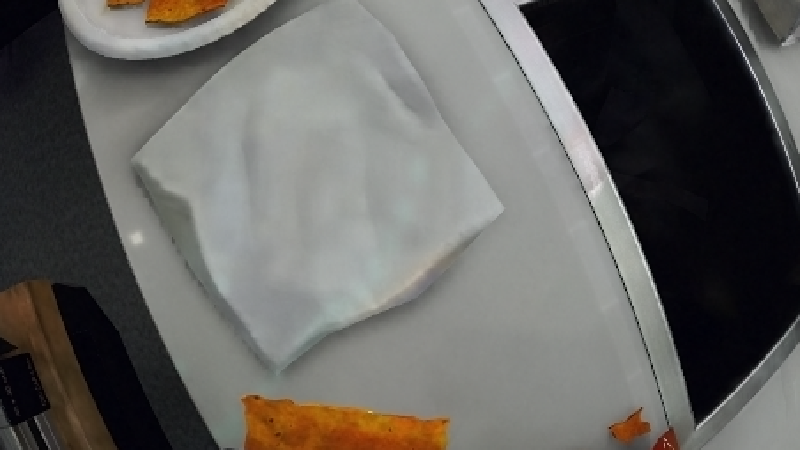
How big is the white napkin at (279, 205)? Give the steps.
Actual size: about 12.5 cm
Endpoints: (189, 264), (435, 105)
Size in the image = sqrt((435 - 189)^2 + (264 - 105)^2) = 293 px
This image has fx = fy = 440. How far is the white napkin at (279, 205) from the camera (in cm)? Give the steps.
Depth = focal length * actual size / size in the image = 440 * 12.5 / 293 = 18.8 cm
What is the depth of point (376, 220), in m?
0.177
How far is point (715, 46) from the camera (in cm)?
21.8
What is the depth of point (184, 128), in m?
0.181
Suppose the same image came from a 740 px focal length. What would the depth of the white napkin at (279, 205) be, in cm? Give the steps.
Depth = focal length * actual size / size in the image = 740 * 12.5 / 293 = 31.6 cm
